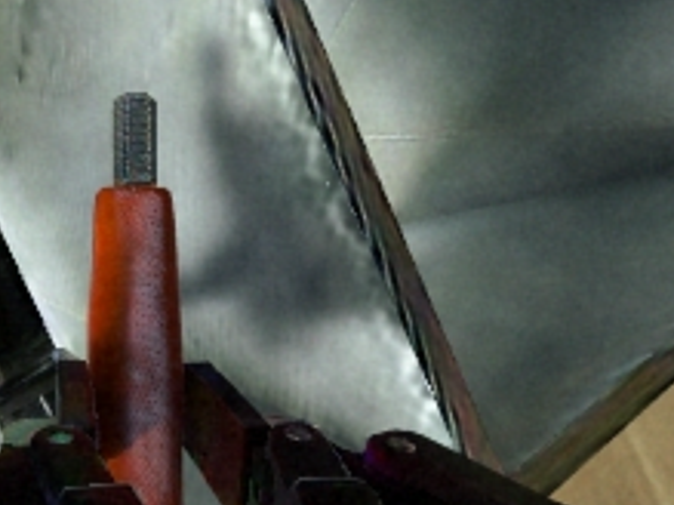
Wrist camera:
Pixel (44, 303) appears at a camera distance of fifteen inches.
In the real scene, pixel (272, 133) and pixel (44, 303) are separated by ten inches, point to point.
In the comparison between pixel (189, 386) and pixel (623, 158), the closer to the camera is pixel (189, 386).
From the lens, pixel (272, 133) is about eight inches away.
